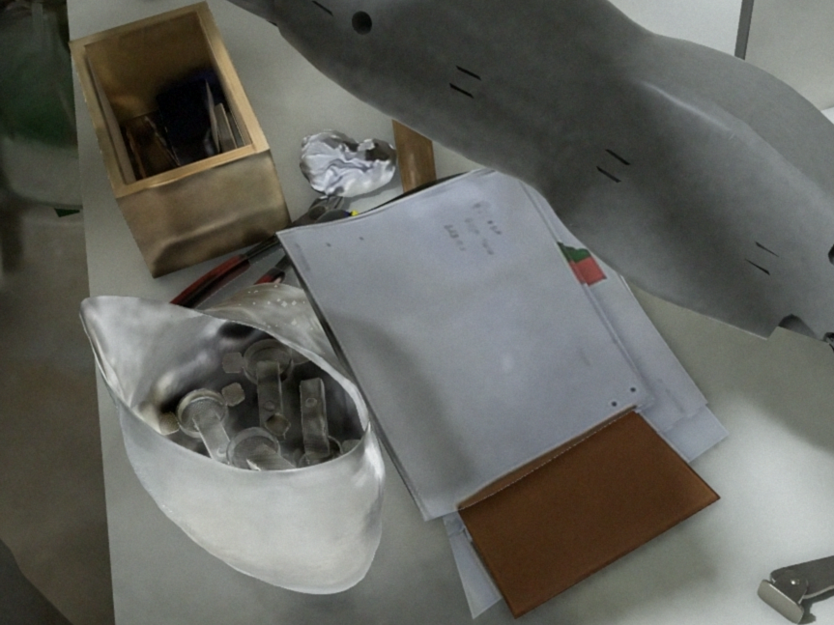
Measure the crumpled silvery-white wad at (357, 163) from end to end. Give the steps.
True size ≈ 7.5 cm
Edge pixels: (299, 163), (397, 163)
Size in pixels = 397 - 299 = 98 px
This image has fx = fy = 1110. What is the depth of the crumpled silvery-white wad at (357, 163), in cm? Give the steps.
Depth = focal length * true size / size in pixels = 1110 * 7.5 / 98 = 84.9 cm
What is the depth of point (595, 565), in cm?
67.5
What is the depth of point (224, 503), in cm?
58.6
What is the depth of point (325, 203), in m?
0.849
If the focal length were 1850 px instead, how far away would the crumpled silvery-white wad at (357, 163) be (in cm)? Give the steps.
Depth = focal length * true size / size in pixels = 1850 * 7.5 / 98 = 141.6 cm
